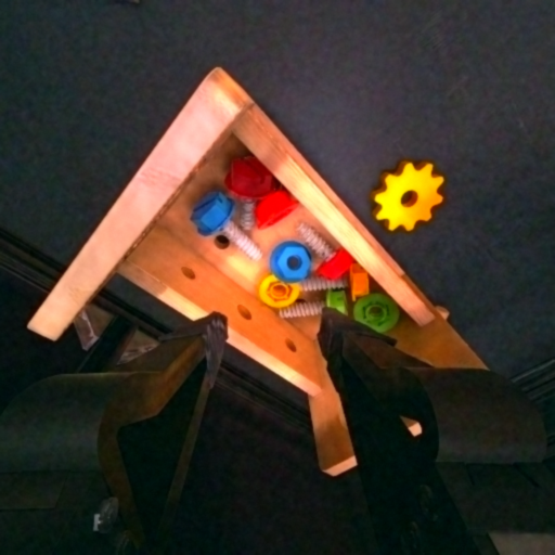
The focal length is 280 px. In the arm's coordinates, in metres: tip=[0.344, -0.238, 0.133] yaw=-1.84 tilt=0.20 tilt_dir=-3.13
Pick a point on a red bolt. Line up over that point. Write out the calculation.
Red bolt: at (247, 172)
Spot straight below the gripper: (267, 233)
Error right in the picture ≈ -0.011 m
Error up in the picture ≈ 0.052 m
Picture right, in the arm's axes = (cos(yaw), sin(yaw)) = (cos(-1.84), sin(-1.84)) = (-0.266, -0.964)
Picture up, in the arm's axes = (-sin(yaw), cos(yaw)) = (0.964, -0.266)
Move = error right × picture right + error up × picture up = -0.011 × (-0.266, -0.964) + 0.052 × (0.964, -0.266) = (0.053, -0.003) m
New position = tip + move = (0.344, -0.238) + (0.053, -0.003) = (0.397, -0.241) m
Distance to move = √(0.053² + (-0.003)²) = 0.053 m
Lined up to begin with (within 0.02 m)? 0.053 ≥ 0.02, so no
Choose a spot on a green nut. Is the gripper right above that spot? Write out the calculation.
Green nut: at (377, 322)
Spot straight below the gripper: (267, 233)
Error right in the picture ≈ 0.087 m
Error up in the picture ≈ -0.062 m
Picture right, in the arm's axes = (cos(yaw), sin(yaw)) = (cos(-1.84), sin(-1.84)) = (-0.266, -0.964)
Picture up, in the arm's axes = (-sin(yaw), cos(yaw)) = (0.964, -0.266)
Move = error right × picture right + error up × picture up = 0.087 × (-0.266, -0.964) + (-0.062) × (0.964, -0.266) = (-0.083, -0.067) m
New position = tip + move = (0.344, -0.238) + (-0.083, -0.067) = (0.261, -0.305) m
Distance to move = √((-0.083)² + (-0.067)²) = 0.107 m
Lined up (within 0.02 m)? 0.107 ≥ 0.02, so no
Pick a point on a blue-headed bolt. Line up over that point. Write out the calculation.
Blue-headed bolt: at (215, 211)
Spot straight below the gripper: (267, 233)
Error right in the picture ≈ -0.034 m
Error up in the picture ≈ 0.028 m
Picture right, in the arm's axes = (cos(yaw), sin(yaw)) = (cos(-1.84), sin(-1.84)) = (-0.266, -0.964)
Picture up, in the arm's axes = (-sin(yaw), cos(yaw)) = (0.964, -0.266)
Move = error right × picture right + error up × picture up = -0.034 × (-0.266, -0.964) + 0.028 × (0.964, -0.266) = (0.036, 0.025) m
New position = tip + move = (0.344, -0.238) + (0.036, 0.025) = (0.380, -0.213) m
Distance to move = √(0.036² + 0.025²) = 0.044 m
Lined up to begin with (within 0.02 m)? 0.044 ≥ 0.02, so no
